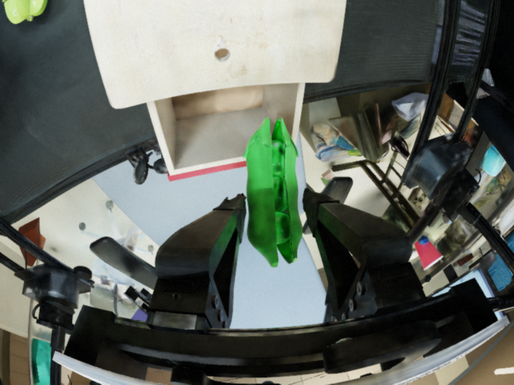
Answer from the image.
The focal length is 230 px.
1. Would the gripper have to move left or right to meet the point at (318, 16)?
right
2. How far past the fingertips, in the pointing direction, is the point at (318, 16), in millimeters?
30
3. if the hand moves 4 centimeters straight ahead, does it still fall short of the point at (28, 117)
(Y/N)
Y.
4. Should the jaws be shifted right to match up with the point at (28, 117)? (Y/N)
N.
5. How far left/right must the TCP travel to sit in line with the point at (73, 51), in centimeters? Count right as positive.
-19.6
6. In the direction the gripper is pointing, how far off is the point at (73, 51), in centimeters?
8.7
